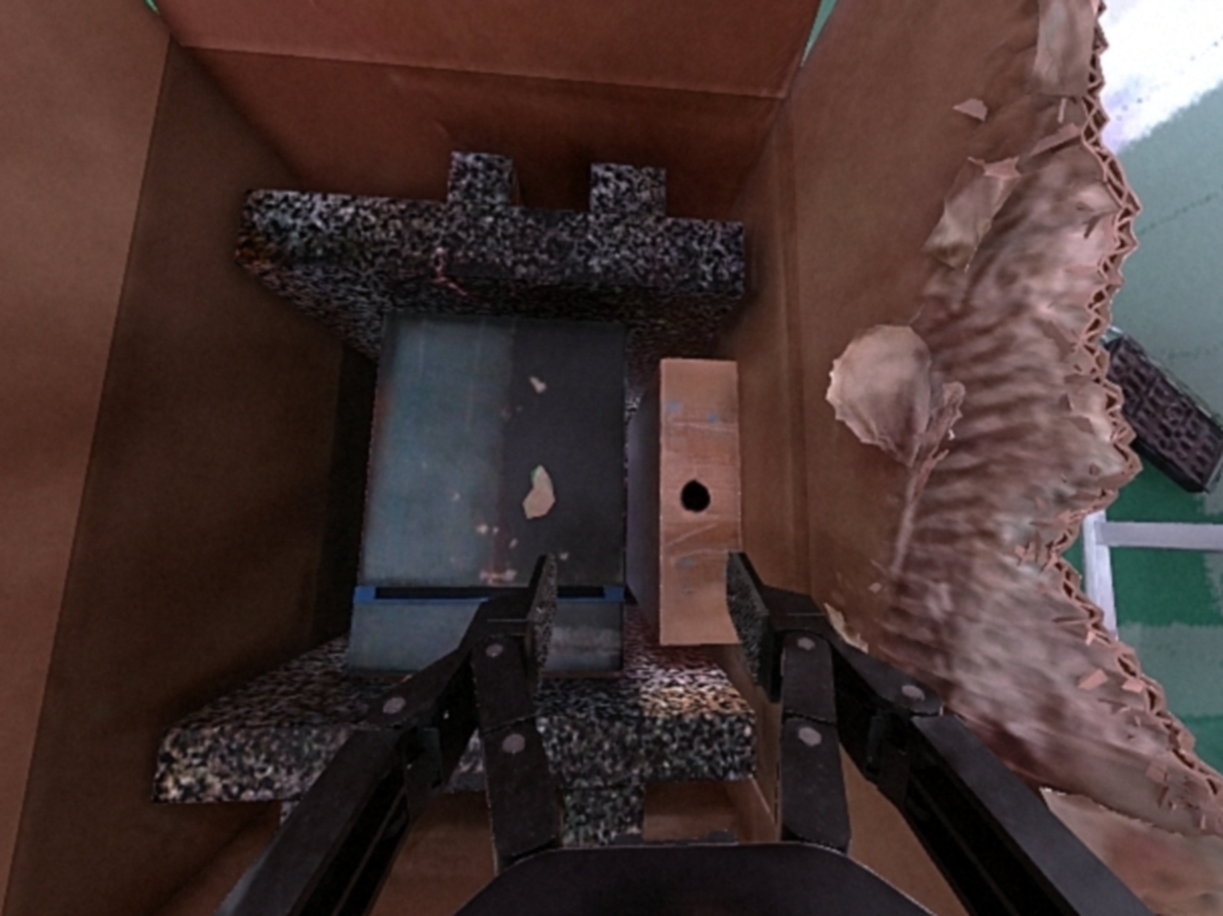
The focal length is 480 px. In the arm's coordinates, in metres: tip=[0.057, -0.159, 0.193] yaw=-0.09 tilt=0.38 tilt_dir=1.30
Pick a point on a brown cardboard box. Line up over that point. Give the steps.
Brown cardboard box: at (683, 471)
Where the gripper would land: (614, 541)
Offset right in the picture ≈ 0.043 m
Offset up in the picture ≈ 0.044 m
Picture right, in the arm's axes = (cos(yaw), sin(yaw)) = (cos(-0.09), sin(-0.09)) = (0.996, -0.090)
Picture up, in the arm's axes = (-sin(yaw), cos(yaw)) = (0.090, 0.996)
Move = offset right * picture right + offset up * picture up = 0.043 * (0.996, -0.090) + 0.044 * (0.090, 0.996) = (0.047, 0.040) m
New position = tip + move = (0.057, -0.159) + (0.047, 0.040) = (0.104, -0.119) m
Distance to move = sqrt(0.047^2 + 0.040^2) = 0.062 m
Lined up to begin with (within 0.02 m)? 0.062 >= 0.02, so no
